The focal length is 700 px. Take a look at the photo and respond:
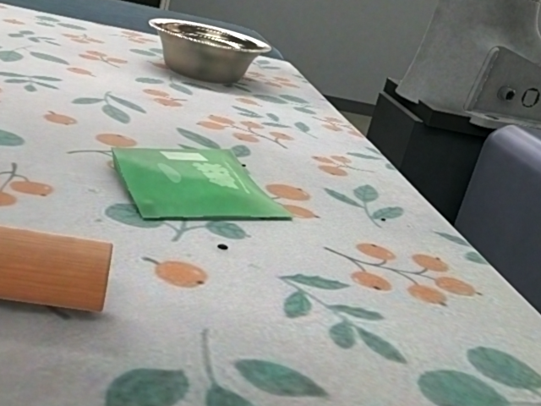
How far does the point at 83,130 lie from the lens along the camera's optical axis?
48.1cm

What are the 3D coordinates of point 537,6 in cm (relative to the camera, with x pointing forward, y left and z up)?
(82.4, -29.9, 22.3)

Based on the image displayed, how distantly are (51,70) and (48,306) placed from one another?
400mm

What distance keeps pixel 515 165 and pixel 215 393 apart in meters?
0.531

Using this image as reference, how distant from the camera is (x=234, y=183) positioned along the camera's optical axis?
0.426m

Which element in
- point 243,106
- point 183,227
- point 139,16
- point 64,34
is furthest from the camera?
point 139,16

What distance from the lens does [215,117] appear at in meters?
0.601

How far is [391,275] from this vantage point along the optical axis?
380mm

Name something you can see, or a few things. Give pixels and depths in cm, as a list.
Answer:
- silver metal bowl [218, 66]: 71.6 cm
- green packet [173, 186]: 39.7 cm

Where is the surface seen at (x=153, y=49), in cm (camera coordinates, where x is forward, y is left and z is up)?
(84.5, 14.3, 18.7)

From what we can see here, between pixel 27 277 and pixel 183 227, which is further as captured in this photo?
pixel 183 227

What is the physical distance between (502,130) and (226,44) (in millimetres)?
311

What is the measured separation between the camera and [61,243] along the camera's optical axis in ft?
0.820

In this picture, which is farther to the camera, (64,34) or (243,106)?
(64,34)

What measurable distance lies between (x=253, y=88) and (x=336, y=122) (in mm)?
114

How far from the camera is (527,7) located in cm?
81.0

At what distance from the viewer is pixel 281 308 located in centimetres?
31.5

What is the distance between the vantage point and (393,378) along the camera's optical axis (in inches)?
11.24
